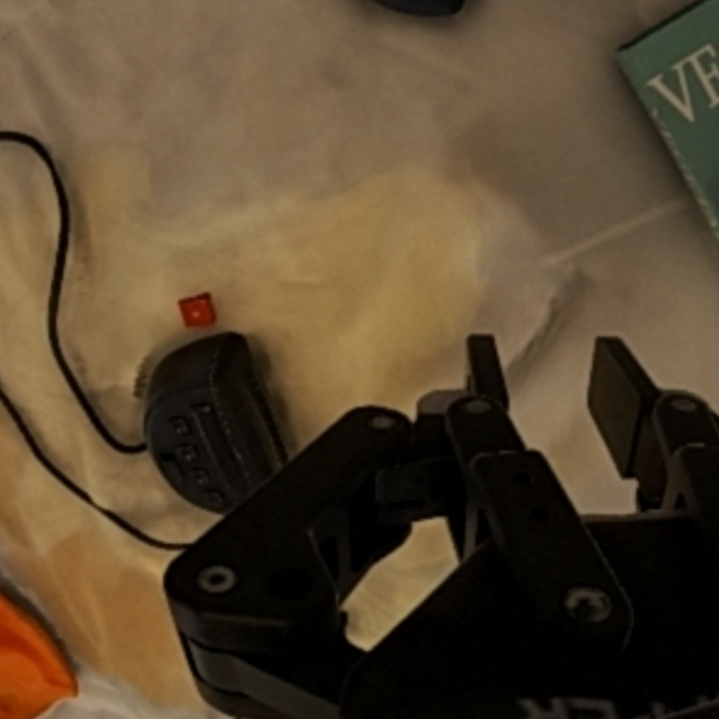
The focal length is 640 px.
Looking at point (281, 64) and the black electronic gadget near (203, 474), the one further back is the black electronic gadget near (203, 474).
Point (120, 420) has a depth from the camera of 34.0 cm.
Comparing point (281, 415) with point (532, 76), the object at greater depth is point (281, 415).
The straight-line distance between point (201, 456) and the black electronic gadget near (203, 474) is 1.1 cm.
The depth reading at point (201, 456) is 30.9 cm.
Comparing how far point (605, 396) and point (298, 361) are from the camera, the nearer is point (605, 396).
